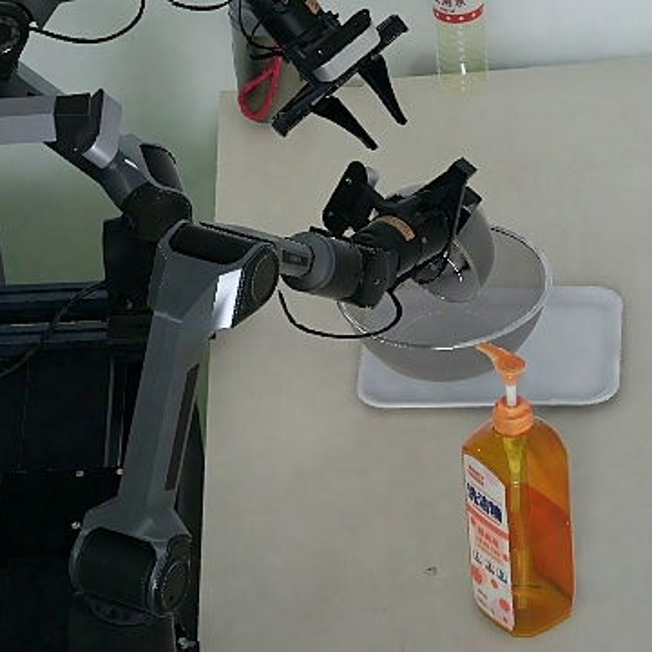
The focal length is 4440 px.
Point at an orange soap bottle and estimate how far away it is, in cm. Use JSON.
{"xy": [524, 466], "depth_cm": 401.3}
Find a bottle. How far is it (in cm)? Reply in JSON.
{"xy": [451, 57], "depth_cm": 482.9}
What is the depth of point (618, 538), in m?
4.232
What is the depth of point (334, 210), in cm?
433.9
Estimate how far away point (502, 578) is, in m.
4.091
